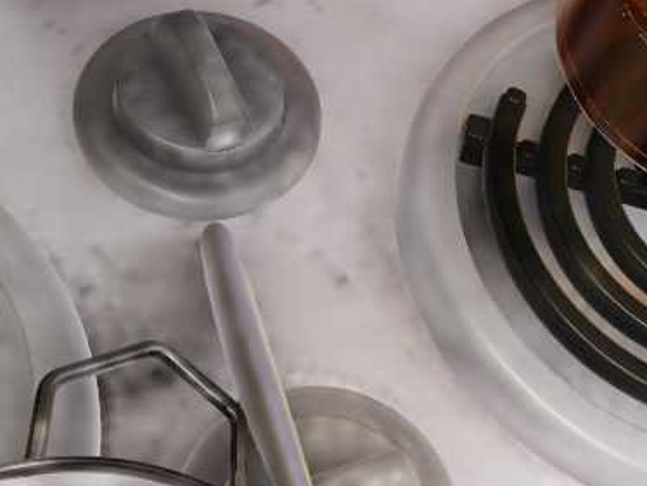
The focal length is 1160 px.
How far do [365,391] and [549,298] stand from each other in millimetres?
41

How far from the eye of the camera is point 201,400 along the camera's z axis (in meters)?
0.23

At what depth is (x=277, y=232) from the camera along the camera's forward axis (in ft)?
0.81

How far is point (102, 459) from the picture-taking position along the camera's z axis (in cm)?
18.2

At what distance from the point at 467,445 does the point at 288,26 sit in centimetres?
10.8

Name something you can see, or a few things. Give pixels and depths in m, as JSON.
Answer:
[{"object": "stove knob", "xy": [173, 115], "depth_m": 0.245}]

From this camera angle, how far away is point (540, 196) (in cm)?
24.2

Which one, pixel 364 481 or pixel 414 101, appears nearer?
pixel 364 481

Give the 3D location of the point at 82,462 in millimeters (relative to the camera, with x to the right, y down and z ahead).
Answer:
(-36, 33, 181)

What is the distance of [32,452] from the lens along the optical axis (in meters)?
0.18

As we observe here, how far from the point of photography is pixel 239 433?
0.20 m

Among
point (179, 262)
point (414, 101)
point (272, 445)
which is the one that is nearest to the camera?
point (272, 445)

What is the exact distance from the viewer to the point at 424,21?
11.11 inches

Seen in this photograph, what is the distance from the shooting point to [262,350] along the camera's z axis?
0.20 meters

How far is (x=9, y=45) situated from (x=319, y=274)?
87mm

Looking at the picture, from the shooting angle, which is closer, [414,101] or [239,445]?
[239,445]

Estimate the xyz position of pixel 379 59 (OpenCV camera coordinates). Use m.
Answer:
(0.013, -0.044, 0.275)

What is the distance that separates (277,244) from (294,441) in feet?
0.21
